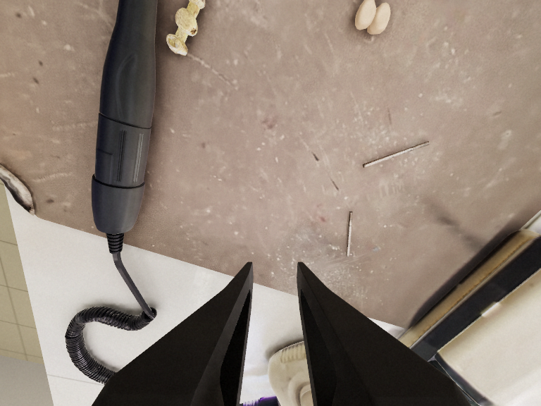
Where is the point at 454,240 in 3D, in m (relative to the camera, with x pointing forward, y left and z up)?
(0.160, -0.159, -0.033)

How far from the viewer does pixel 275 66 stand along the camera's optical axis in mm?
114

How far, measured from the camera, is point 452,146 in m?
0.131

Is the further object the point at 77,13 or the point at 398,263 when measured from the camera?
the point at 398,263

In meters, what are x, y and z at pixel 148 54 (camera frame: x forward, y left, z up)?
(0.102, 0.067, 0.081)

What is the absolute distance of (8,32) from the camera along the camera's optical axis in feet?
0.360

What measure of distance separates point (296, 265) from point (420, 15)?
18.7cm

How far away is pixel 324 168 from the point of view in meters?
0.138

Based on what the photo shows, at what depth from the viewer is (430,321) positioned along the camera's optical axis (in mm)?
187

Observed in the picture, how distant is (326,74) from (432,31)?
6.2cm

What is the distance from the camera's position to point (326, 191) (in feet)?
0.475

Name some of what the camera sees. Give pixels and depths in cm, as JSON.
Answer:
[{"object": "coiled black handpiece cord", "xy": [72, 331], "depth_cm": 20.1}, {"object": "black rotary handpiece", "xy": [124, 102], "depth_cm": 10.3}, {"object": "thin rod", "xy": [411, 148], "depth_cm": 12.9}]

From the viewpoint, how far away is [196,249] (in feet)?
0.551

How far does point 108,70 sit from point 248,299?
14.0 cm

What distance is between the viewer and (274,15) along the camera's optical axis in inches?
4.13

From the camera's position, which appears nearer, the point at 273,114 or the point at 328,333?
the point at 328,333

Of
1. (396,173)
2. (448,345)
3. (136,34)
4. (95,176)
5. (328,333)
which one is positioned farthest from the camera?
(448,345)

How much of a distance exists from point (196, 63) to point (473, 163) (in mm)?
202
